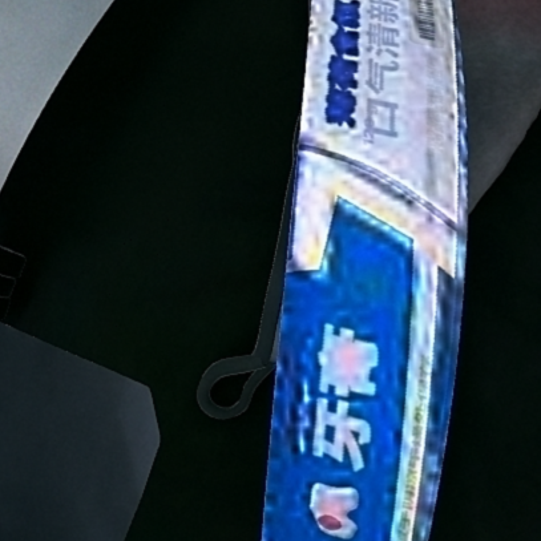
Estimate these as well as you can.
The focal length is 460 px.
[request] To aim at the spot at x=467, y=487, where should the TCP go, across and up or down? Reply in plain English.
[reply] 0.057 metres to the right and 0.088 metres down, then it's aligned.
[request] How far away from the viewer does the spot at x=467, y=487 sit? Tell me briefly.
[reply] 0.172 metres.
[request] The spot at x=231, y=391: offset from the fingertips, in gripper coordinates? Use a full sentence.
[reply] It's 0.040 metres to the left, 0.069 metres down and 0.104 metres forward in the gripper's frame.
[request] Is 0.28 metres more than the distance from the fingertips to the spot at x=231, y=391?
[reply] yes
